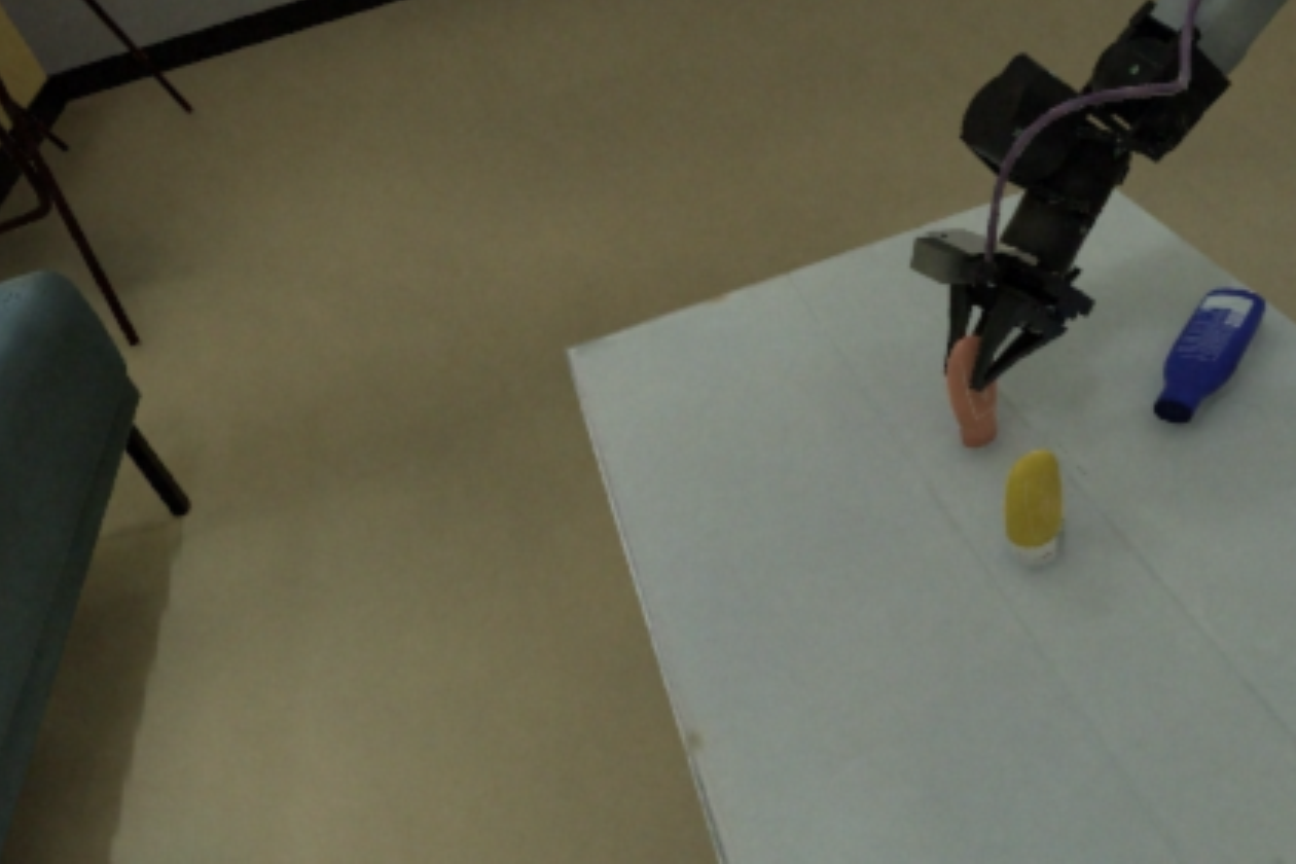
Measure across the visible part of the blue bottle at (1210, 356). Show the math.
Actual size ≈ 4.9 cm
Opposite edges: (1179, 339), (1234, 370)
Apparent size = √((1234 - 1179)² + (370 - 339)²) = 63 px
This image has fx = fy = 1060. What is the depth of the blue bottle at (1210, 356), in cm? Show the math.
Depth = focal length × actual size / apparent size = 1060 × 4.9 / 63 = 82.4 cm
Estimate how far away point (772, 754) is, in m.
0.696
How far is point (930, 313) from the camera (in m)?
1.018
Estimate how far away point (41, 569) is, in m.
1.176
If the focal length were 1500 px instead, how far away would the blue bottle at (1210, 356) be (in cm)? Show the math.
Depth = focal length × actual size / apparent size = 1500 × 4.9 / 63 = 116.7 cm
